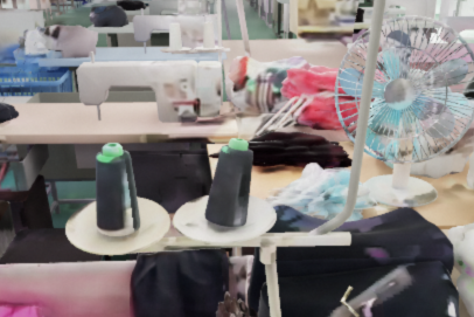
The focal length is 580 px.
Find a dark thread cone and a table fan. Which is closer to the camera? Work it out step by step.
Dark thread cone: at (225, 179), depth ≈ 78.6 cm
Table fan: at (405, 87), depth ≈ 142.3 cm
Comparison: 78.6 < 142.3
Answer: dark thread cone
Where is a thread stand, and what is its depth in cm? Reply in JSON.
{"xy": [85, 220], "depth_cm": 82.8}
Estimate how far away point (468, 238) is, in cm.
117.0
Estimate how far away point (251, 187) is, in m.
1.763
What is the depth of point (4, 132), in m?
2.189
